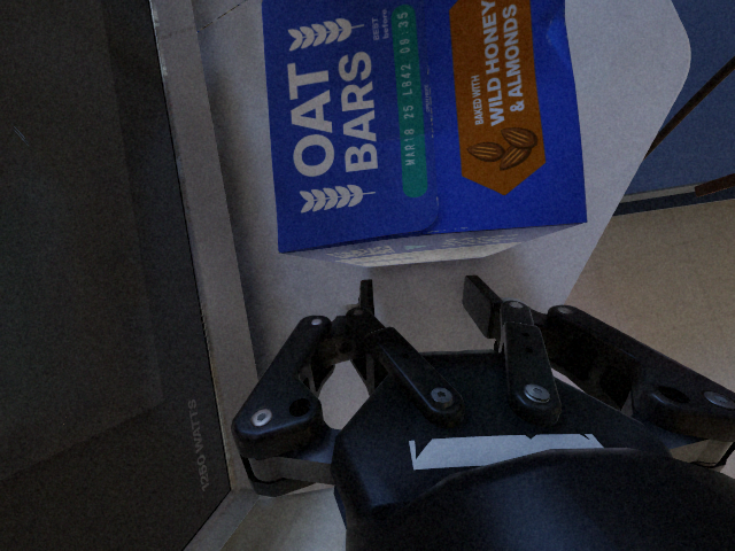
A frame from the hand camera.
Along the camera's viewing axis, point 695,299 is 76.3 centimeters out.
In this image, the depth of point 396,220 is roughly 8.3 centimeters.
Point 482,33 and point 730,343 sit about 122.4 centimeters from each other.
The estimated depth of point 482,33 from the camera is 8.1 centimeters.
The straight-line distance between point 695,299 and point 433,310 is 105.3 centimeters.
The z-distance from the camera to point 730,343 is 74.5 centimeters.
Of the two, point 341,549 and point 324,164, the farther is point 341,549.
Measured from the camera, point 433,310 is 21.2 centimeters away.
